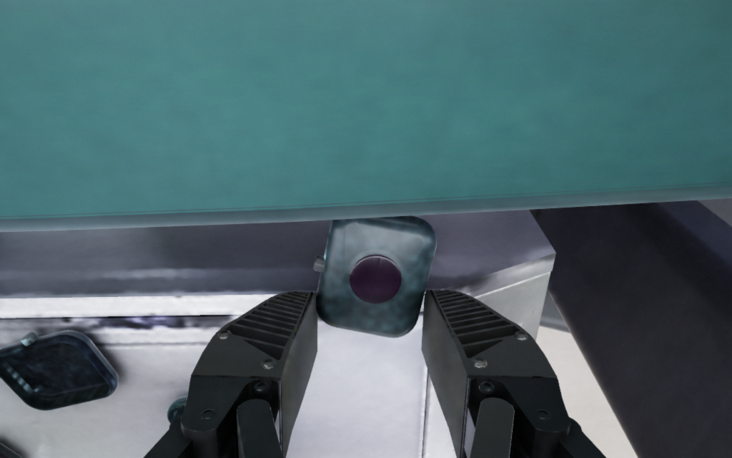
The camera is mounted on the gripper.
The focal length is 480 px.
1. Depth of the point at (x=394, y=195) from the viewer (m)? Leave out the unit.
0.137
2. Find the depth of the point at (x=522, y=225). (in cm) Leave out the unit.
24.6
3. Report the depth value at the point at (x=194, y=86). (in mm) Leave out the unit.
121
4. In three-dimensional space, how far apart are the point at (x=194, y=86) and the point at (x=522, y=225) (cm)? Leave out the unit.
17.9
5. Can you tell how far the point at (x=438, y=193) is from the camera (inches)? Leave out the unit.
5.4
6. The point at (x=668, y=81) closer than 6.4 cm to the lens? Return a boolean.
false
